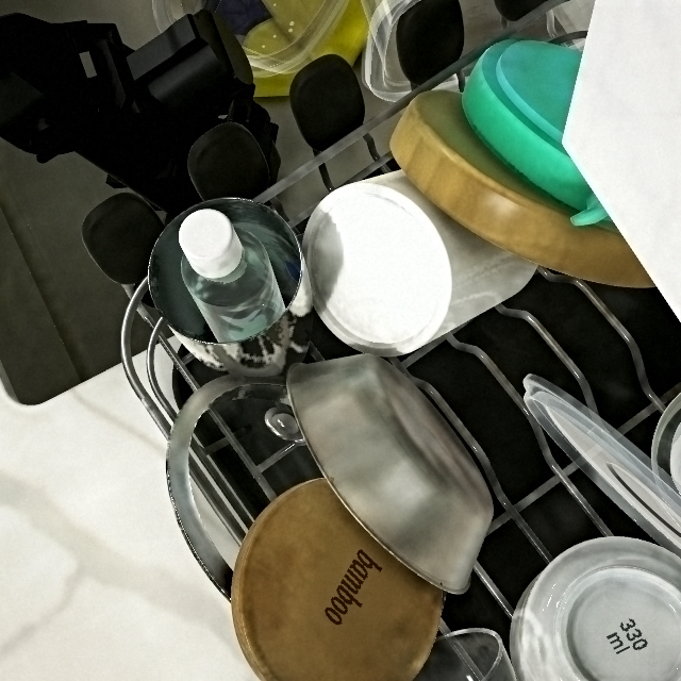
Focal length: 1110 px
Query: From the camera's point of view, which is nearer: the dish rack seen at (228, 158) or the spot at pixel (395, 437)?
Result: The spot at pixel (395, 437)
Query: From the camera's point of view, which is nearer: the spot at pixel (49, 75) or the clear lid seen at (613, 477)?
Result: The clear lid seen at (613, 477)
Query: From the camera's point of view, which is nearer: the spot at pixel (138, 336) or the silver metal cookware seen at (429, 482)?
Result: The silver metal cookware seen at (429, 482)
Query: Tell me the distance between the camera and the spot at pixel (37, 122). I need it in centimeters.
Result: Approx. 67.5 cm
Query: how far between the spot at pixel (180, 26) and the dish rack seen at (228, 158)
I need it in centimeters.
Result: Approx. 19.9 cm
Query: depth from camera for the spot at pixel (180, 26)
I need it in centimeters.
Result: Approx. 69.8 cm
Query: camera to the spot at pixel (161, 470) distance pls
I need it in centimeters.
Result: Approx. 62.8 cm
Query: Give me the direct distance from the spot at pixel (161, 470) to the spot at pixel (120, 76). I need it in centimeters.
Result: Approx. 25.6 cm
